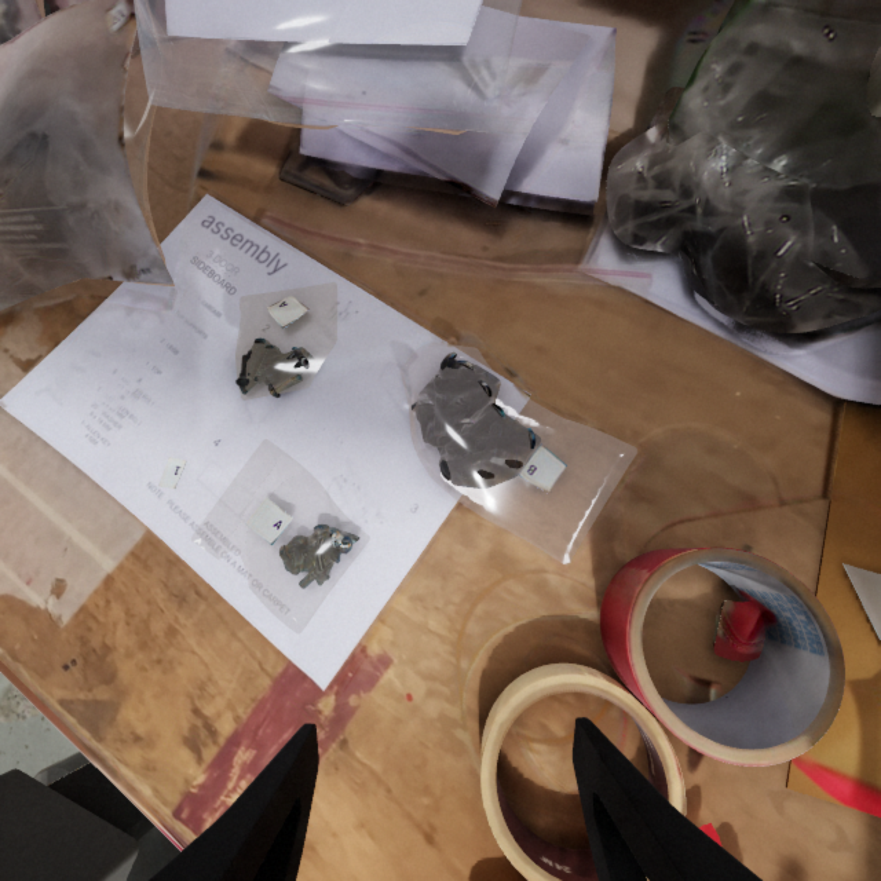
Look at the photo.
For pointing at the beige masking tape roll seen at (547, 863), the required shift in the wrist image is down.
Depth-wise, along the approach, the white instruction sheet seen at (160, 405) lies in front of the fingers by 20.8 centimeters.
As shown by the wrist cam, the gripper reaches the white instruction sheet seen at (160, 405) in aim by moving up.
For the tool tip to get to the surface at (109, 412), move it 23.1 centimeters left, 4.6 centimeters up and 20.8 centimeters forward.
From the hand's current position, the beige masking tape roll seen at (547, 863) is to the right.
